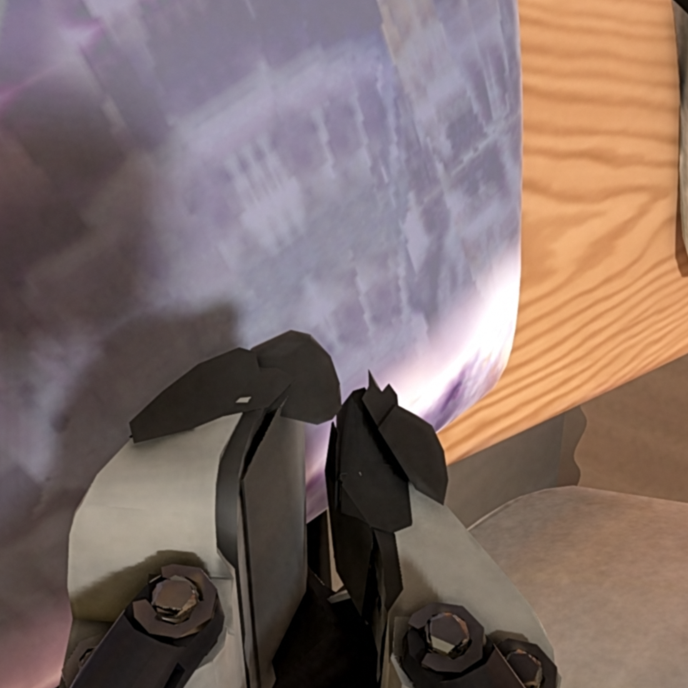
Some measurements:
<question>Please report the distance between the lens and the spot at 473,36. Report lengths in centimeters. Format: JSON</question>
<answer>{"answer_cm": 18.9}</answer>
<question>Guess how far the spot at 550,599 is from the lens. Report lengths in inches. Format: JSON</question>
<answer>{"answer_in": 12.3}</answer>
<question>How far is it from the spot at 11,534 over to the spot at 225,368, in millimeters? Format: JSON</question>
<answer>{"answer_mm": 70}</answer>
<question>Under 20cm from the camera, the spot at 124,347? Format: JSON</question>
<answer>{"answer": true}</answer>
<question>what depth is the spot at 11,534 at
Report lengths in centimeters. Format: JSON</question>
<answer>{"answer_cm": 15.0}</answer>
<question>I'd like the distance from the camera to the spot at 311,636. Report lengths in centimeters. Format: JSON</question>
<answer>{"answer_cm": 13.3}</answer>
